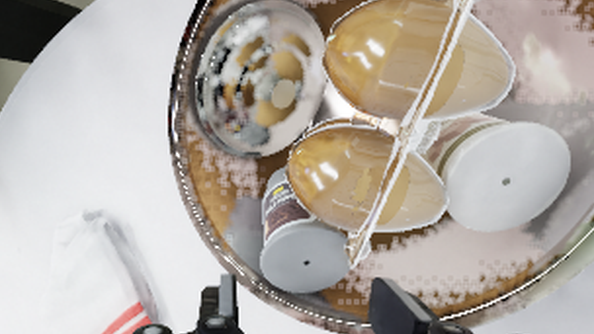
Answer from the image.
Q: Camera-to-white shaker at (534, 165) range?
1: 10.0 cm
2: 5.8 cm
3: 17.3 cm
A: 3: 17.3 cm
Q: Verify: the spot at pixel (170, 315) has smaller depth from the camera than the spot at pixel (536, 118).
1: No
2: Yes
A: 1: No
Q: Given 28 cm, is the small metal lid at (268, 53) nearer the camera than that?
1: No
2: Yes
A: 2: Yes
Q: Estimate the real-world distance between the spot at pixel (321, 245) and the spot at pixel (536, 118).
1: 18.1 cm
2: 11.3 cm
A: 2: 11.3 cm
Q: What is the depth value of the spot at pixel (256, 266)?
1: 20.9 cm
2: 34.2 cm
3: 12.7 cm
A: 1: 20.9 cm
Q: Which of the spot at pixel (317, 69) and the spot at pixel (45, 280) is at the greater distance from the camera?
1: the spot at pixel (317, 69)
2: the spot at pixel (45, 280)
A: 2: the spot at pixel (45, 280)
